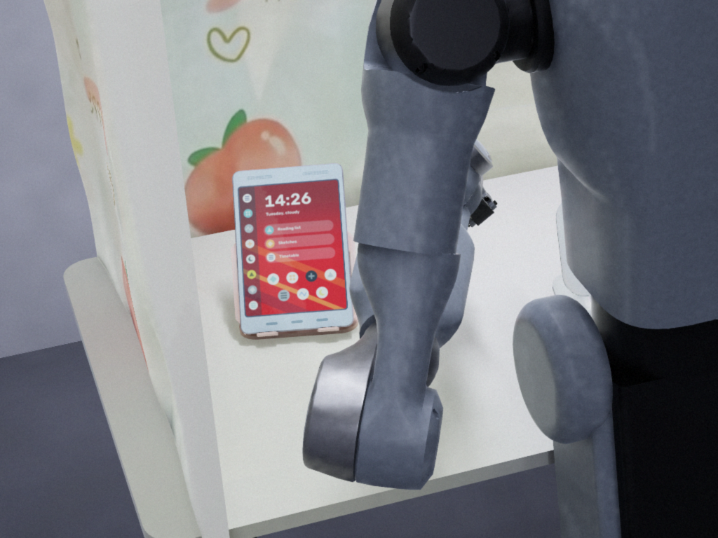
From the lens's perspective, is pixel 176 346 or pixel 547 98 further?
pixel 176 346

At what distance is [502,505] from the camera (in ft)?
9.482

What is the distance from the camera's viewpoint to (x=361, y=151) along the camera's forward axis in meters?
2.312

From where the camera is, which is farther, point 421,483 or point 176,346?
point 176,346

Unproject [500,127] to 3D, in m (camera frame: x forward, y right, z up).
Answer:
(2.350, 0.197, 0.197)

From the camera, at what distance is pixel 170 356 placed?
65.03 inches

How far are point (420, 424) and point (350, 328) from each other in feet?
2.053

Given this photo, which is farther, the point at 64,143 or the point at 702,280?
the point at 64,143

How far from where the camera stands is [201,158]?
7.320 ft

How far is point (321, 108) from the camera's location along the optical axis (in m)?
2.274

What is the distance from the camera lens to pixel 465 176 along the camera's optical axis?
141.5 centimetres

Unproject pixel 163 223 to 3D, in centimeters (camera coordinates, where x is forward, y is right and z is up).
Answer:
(148.7, -17.2, 4.0)

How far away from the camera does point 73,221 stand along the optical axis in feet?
10.826

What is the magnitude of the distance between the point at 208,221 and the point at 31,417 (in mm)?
1070

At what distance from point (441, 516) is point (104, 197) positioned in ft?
3.494

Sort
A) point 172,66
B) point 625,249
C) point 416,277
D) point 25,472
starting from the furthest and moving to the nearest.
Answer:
1. point 25,472
2. point 172,66
3. point 625,249
4. point 416,277

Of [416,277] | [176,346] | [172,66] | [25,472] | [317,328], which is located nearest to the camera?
[416,277]

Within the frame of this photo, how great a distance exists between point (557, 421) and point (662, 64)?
392 mm

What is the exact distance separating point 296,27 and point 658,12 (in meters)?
0.940

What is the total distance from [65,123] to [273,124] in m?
1.042

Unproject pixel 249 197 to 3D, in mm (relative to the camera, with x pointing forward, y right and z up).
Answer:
(2043, -132, 87)

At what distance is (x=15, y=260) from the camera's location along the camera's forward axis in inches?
130.02

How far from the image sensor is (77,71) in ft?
6.553
